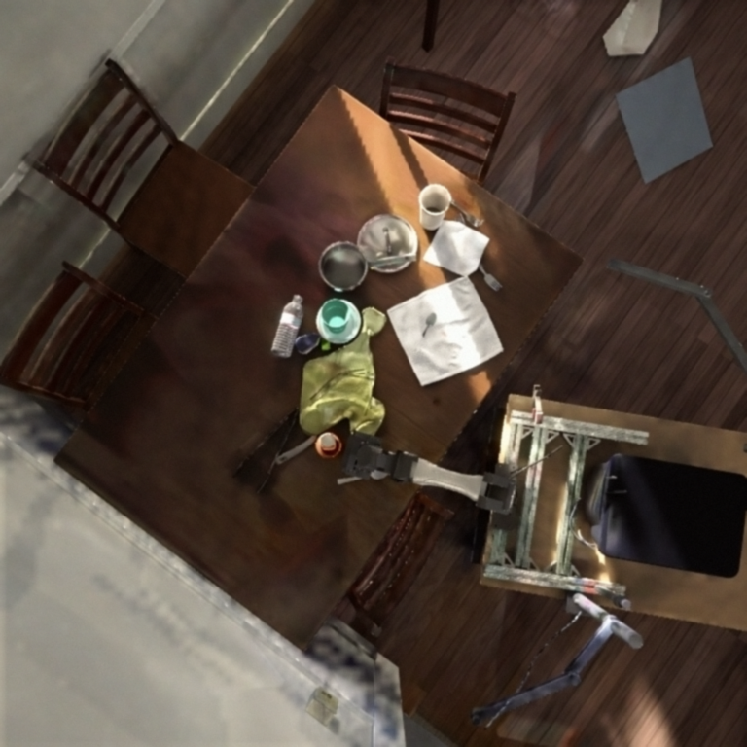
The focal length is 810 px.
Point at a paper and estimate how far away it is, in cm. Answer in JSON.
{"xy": [649, 152], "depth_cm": 340.7}
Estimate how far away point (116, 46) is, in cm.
251.4
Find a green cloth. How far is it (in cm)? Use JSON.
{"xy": [353, 382], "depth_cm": 252.1}
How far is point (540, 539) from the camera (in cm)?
248.9
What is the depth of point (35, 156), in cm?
248.8
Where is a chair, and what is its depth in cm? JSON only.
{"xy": [63, 286], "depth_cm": 244.1}
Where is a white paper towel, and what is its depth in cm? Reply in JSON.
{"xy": [459, 344], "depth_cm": 255.8}
